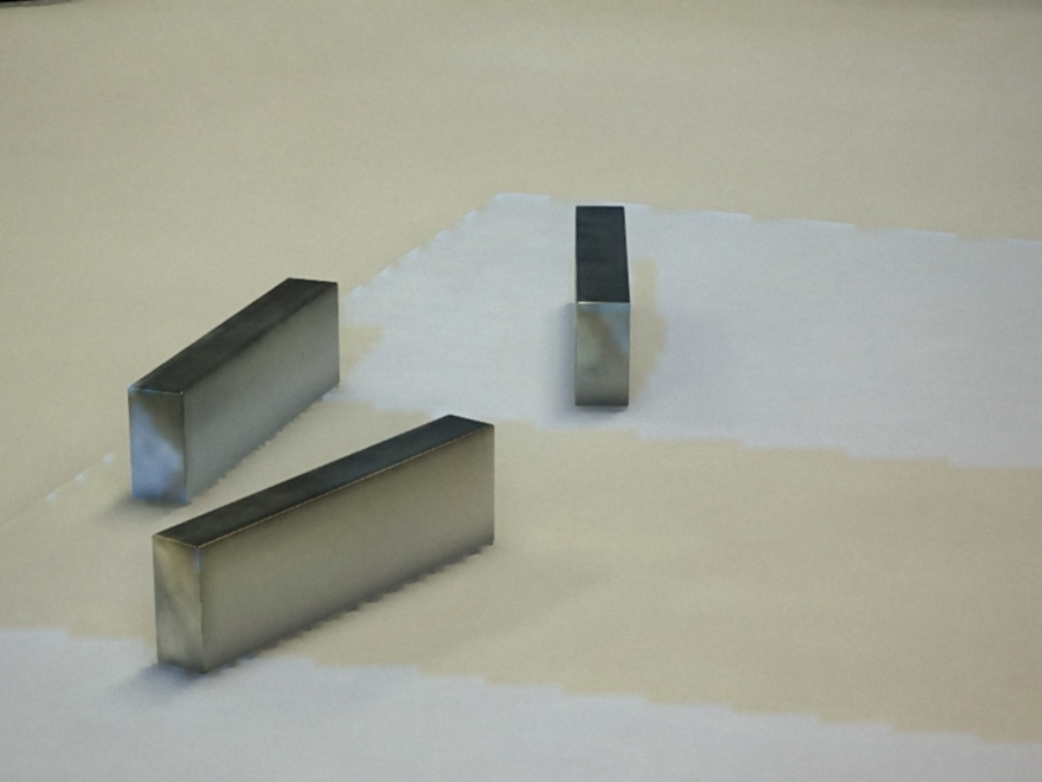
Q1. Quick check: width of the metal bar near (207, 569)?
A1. approx. 1.8 cm

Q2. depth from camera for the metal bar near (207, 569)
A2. approx. 38.1 cm

